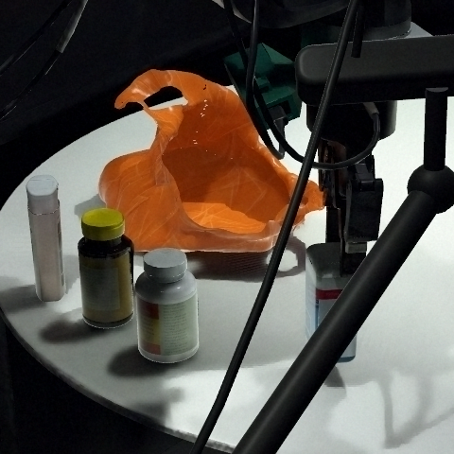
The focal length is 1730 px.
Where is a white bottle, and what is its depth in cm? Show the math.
Pixel: (171, 315)
Edges: (137, 318), (197, 315)
Apparent span = √((197 - 137)² + (318 - 315)²) = 60 px
Real span ≈ 5.5 cm
Distance from the camera = focal length · real span / apparent span = 1730 · 5.5 / 60 = 158.6 cm
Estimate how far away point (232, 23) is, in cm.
119.0
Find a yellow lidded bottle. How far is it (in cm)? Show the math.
Pixel: (113, 293)
Edges: (80, 283), (133, 280)
Apparent span = √((133 - 80)² + (283 - 280)²) = 53 px
Real span ≈ 5.0 cm
Distance from the camera = focal length · real span / apparent span = 1730 · 5.0 / 53 = 163.2 cm
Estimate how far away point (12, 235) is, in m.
1.821
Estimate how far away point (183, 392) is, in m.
1.528
